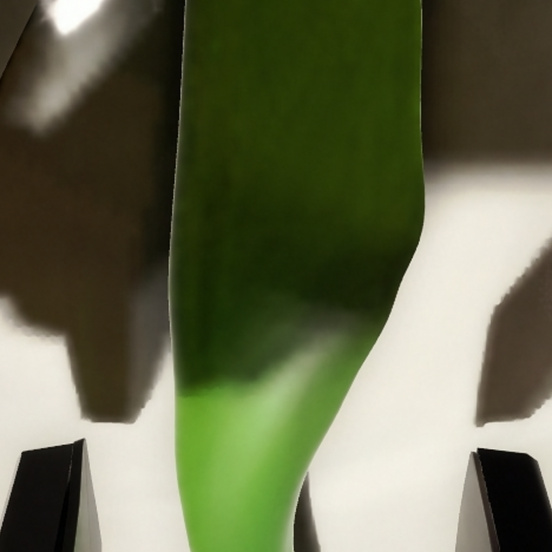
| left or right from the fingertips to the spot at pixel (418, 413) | right |
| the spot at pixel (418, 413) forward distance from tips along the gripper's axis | 12mm |
